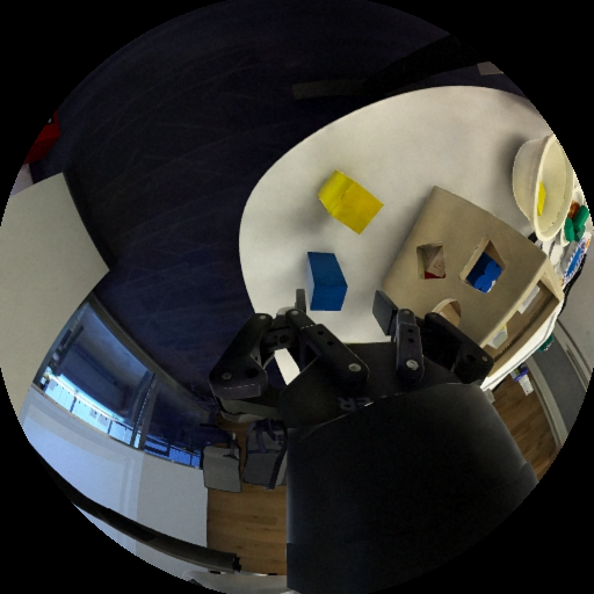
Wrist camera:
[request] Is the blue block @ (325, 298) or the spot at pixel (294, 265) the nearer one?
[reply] blue block @ (325, 298)
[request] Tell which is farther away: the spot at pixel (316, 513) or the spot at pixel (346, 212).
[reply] spot at pixel (346, 212)
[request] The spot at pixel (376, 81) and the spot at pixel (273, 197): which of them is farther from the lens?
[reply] spot at pixel (376, 81)
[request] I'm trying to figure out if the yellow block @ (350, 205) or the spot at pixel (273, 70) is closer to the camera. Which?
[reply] yellow block @ (350, 205)
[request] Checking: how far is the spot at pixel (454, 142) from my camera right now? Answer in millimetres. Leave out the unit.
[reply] 131
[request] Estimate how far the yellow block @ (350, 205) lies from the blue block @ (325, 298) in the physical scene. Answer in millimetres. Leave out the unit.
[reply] 83
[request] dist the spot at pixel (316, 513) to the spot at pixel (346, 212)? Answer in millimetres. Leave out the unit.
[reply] 147
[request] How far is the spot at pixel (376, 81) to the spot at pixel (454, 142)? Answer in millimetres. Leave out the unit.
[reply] 596
